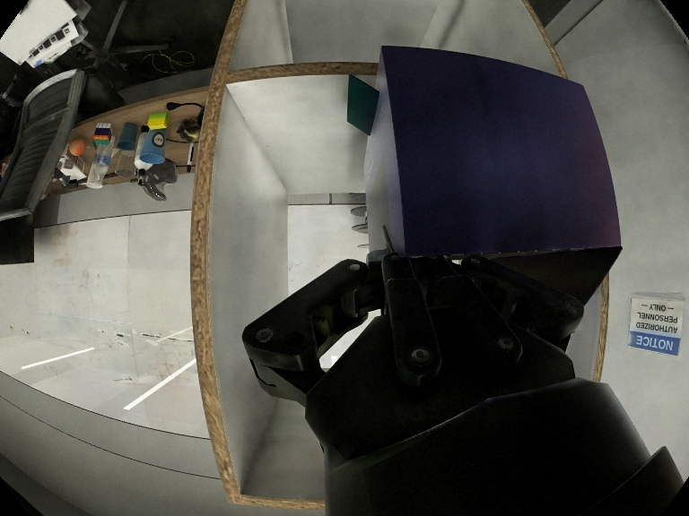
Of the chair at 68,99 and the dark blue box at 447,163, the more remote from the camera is the chair.
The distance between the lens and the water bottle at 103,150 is 27.1 inches.
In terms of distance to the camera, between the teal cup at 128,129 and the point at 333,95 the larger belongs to the teal cup at 128,129.
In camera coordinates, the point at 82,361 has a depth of 43.4 inches.
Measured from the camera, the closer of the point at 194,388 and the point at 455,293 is the point at 455,293.
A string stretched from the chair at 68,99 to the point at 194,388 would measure 54.9 inches.
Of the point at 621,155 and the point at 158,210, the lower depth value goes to the point at 621,155.
